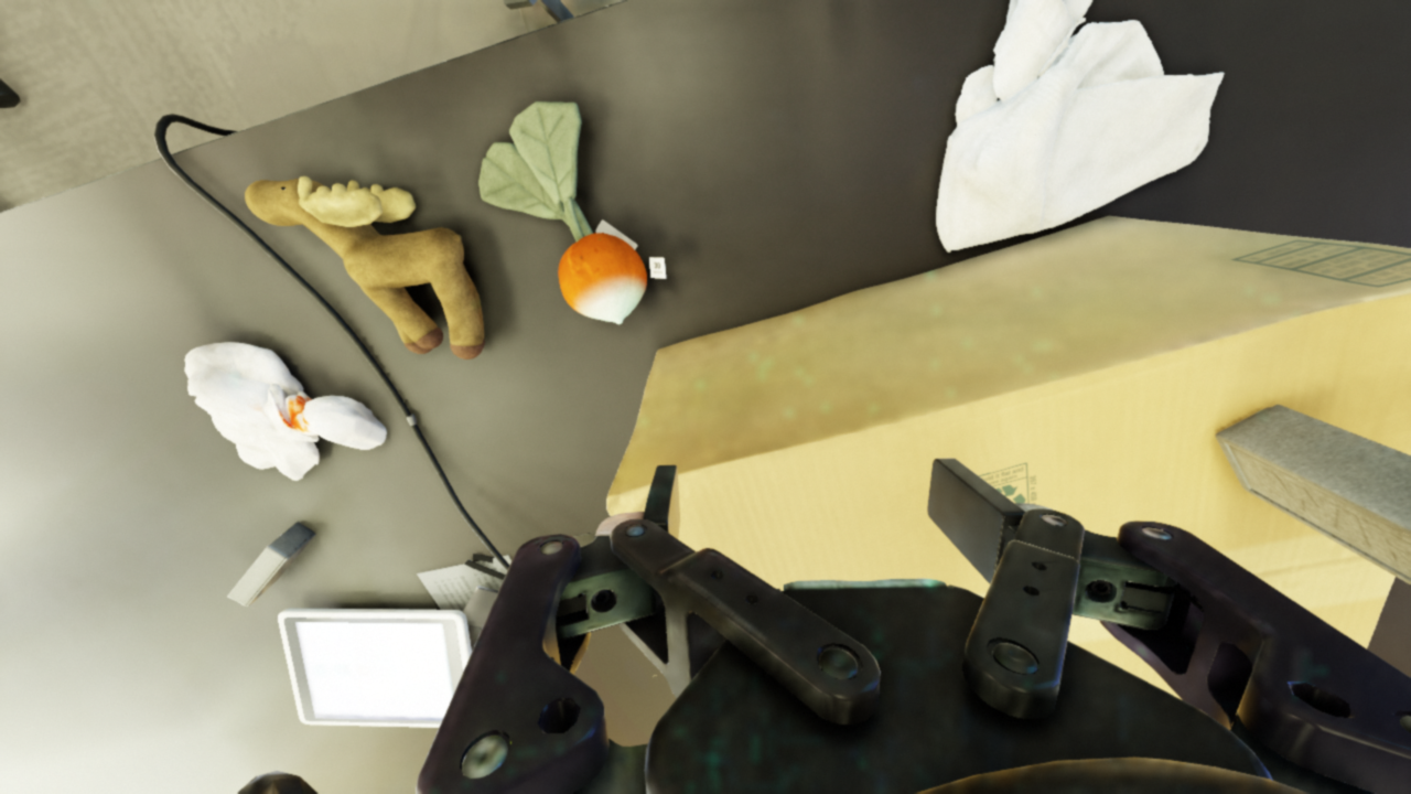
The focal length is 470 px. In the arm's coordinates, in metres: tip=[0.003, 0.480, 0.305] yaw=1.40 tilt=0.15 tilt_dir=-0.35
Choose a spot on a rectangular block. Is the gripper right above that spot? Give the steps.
Rectangular block: at (1272, 451)
Going straight down, the gripper lands at: (745, 278)
Gap right in the picture ~ 0.248 m
Gap up in the picture ~ -0.035 m
Picture right, in the arm's axes = (cos(yaw), sin(yaw)) = (cos(1.40), sin(1.40)) = (0.170, 0.985)
Picture up, in the arm's axes = (-sin(yaw), cos(yaw)) = (-0.985, 0.170)
Move = gap right * picture right + gap up * picture up = 0.248 * (0.170, 0.985) + (-0.035) * (-0.985, 0.170) = (0.077, 0.238) m
Goal = tip + move = (0.003, 0.480) + (0.077, 0.238) = (0.080, 0.718) m
Distance to move = sqrt(0.077**2 + 0.238**2) = 0.250 m
Lined up (within 0.02 m)? 0.250 >= 0.02, so no
